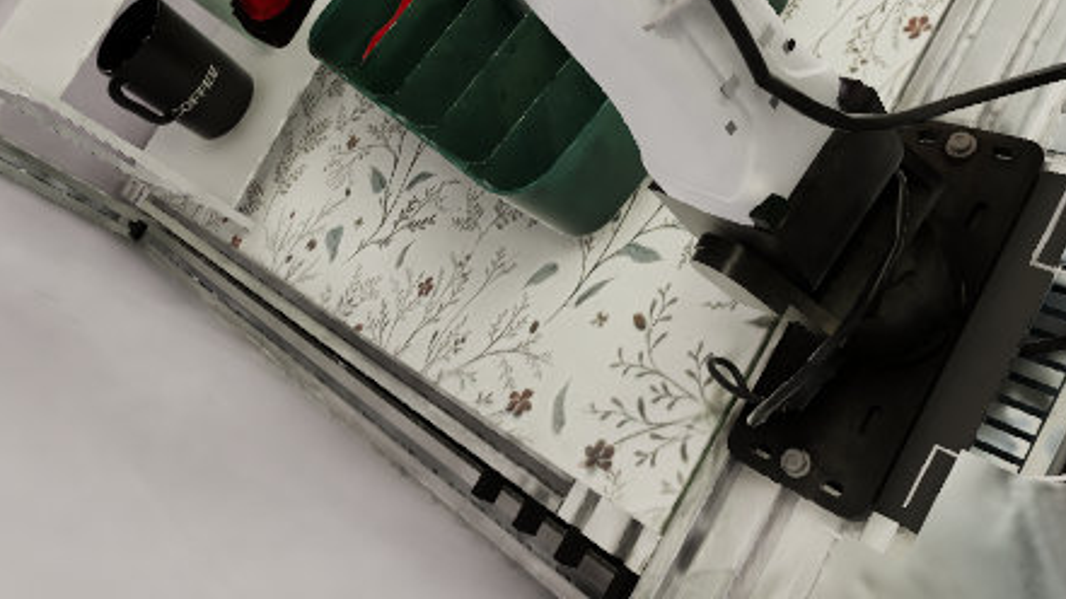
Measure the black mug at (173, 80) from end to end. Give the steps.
Real size ≈ 13.5 cm
Edges: (111, 29), (231, 128)
Size in the image = √((231 − 111)² + (128 − 29)²) = 156 px
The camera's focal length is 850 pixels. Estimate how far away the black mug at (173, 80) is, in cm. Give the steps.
Distance = focal length × real size / size in the image = 850 × 13.5 / 156 = 73.6 cm
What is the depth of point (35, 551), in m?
0.22
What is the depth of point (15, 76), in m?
0.59
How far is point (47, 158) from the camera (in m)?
0.90
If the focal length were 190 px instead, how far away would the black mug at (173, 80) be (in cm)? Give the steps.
Distance = focal length × real size / size in the image = 190 × 13.5 / 156 = 16.4 cm
